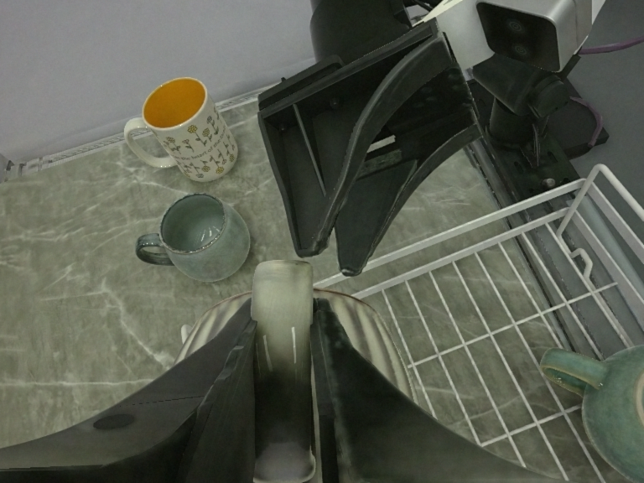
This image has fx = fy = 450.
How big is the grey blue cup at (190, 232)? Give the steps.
Actual size ≈ 10.7 cm
Edge pixels: (160, 222), (248, 252)
Size in pixels = √((248 - 160)² + (252 - 222)²) = 93 px
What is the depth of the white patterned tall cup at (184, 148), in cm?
57.7
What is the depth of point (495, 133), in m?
0.54
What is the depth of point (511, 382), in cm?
45.5
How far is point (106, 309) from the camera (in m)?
0.59
